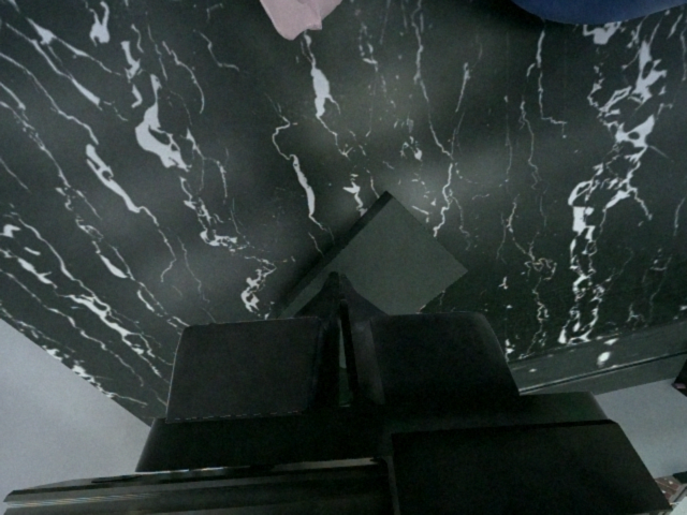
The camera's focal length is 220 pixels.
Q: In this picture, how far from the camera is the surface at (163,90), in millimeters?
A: 151mm.
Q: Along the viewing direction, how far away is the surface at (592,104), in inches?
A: 6.5in.
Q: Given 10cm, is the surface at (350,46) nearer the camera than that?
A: Nope.
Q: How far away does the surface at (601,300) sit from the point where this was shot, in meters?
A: 0.250m.
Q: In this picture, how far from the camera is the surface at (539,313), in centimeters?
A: 25.5cm.
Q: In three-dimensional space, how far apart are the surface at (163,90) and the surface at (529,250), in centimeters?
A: 32.6cm.
